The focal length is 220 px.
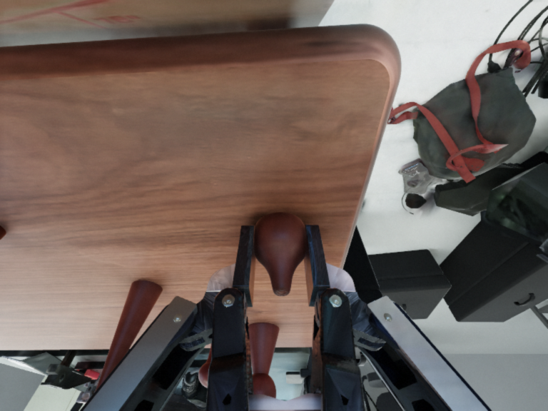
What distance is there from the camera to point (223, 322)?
8.0cm

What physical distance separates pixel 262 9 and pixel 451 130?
0.953 m

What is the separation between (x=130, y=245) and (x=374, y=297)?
0.891 meters

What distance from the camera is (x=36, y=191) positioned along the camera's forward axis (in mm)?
114

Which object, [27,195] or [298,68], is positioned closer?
[298,68]

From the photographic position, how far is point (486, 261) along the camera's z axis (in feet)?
3.789

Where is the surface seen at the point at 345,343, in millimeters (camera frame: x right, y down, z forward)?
(25, 48, 75)

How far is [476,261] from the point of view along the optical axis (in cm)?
121.7

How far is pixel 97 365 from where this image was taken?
409mm

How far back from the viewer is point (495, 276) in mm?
1110

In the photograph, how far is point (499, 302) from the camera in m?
1.152

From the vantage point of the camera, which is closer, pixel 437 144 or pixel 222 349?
pixel 222 349

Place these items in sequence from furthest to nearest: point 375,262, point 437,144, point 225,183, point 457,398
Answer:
point 375,262 → point 437,144 → point 225,183 → point 457,398

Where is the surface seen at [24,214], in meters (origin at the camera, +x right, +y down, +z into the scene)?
(-0.145, 0.005, 0.125)

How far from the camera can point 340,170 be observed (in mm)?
104

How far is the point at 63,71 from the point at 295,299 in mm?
205

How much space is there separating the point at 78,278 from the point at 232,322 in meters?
0.172

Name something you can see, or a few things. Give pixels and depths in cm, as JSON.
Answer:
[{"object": "dark red tall thin cone", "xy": [150, 293], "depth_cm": 17.3}, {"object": "rucksack", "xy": [474, 115], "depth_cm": 72.8}]
